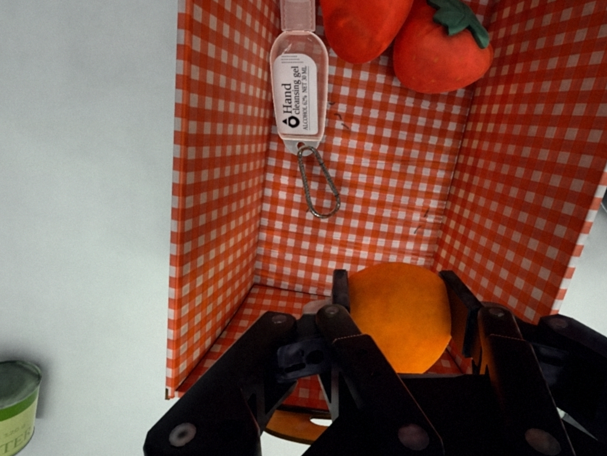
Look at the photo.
does the red fruit at (428, 64) sit further than 7 centimetres away from the lens yes
Is it the hand sanitizer bottle at (301, 64) or the green can at (4, 426) that's farther from the camera? green can
Which has the lower depth value, the surface at (472, 155) or the surface at (568, 364)? surface at (568, 364)
